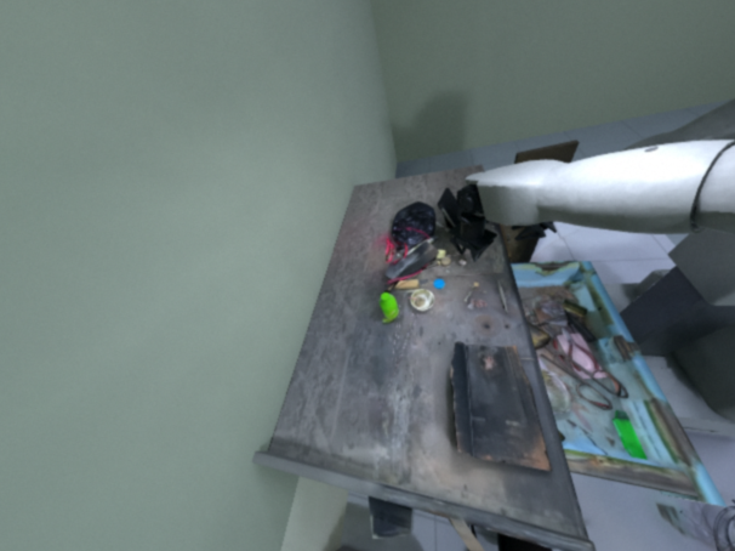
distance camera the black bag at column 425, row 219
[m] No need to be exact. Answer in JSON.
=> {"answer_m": 0.84}
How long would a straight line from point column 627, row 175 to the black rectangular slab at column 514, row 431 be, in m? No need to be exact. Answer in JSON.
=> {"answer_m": 0.45}
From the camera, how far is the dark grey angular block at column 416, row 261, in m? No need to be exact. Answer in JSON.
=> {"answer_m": 0.73}
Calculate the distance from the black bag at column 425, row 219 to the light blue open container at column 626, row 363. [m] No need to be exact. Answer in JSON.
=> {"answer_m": 0.63}
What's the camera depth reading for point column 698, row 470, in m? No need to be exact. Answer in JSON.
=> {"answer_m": 0.40}
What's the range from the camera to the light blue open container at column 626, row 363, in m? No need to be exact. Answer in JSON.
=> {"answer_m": 0.51}
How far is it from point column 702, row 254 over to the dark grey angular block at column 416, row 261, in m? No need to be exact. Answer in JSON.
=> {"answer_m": 0.66}
